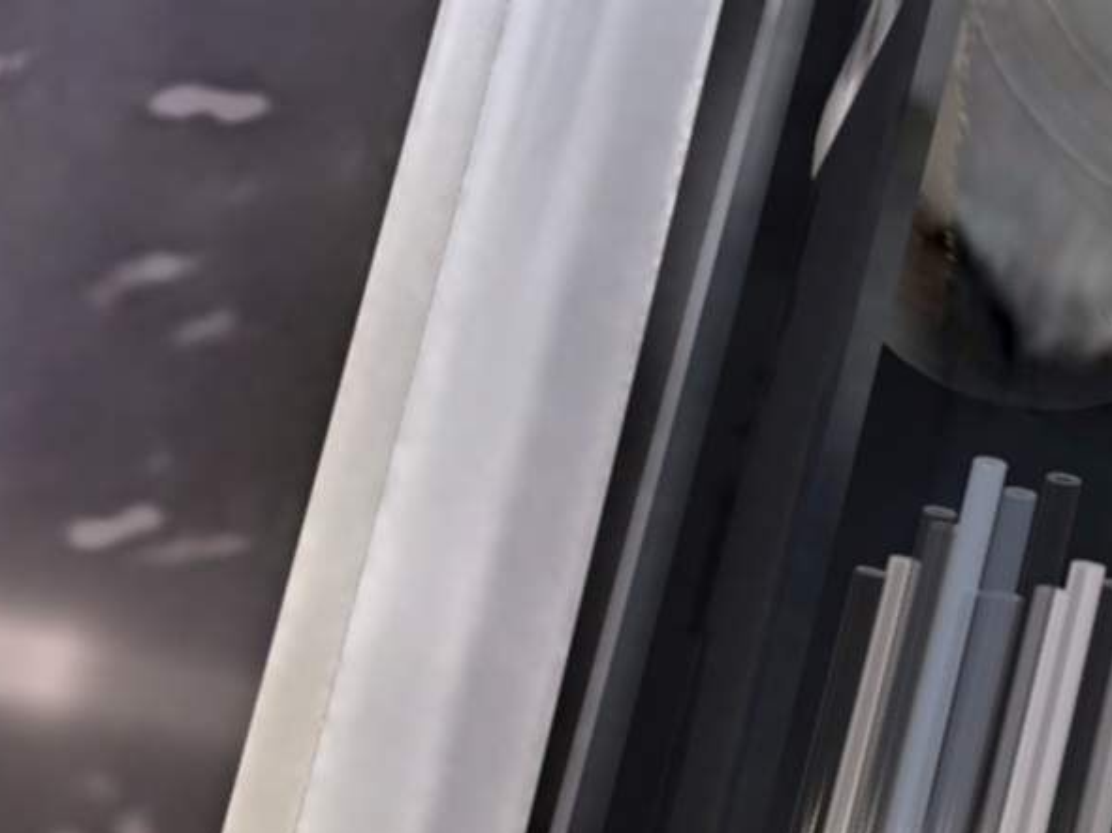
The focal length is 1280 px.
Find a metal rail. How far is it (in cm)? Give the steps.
Location: (578, 294)
Edges: (376, 514), (588, 564)
Size in the image = √((588 - 376)² + (564 - 514)²) = 218 px
Actual size ≈ 4.0 cm
Distance from the camera = focal length × actual size / size in the image = 1280 × 4.0 / 218 = 23.5 cm
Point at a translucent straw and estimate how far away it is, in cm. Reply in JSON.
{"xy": [932, 724], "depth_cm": 23.7}
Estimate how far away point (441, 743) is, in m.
0.23
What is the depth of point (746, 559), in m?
0.20
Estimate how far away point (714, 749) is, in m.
0.18
